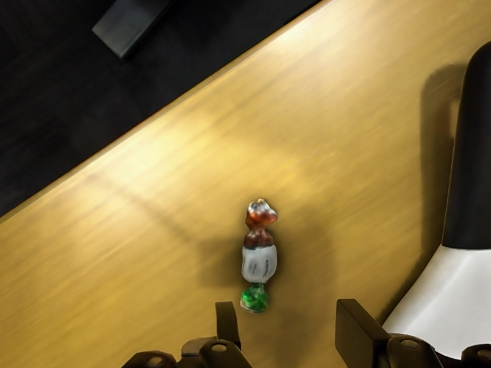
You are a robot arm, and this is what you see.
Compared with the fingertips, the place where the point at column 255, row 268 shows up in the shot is higher.
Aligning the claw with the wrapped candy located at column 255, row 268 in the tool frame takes 0.3 centimeters to the left and 0.4 centimeters up.
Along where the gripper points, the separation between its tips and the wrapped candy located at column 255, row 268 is 6.1 centimeters.
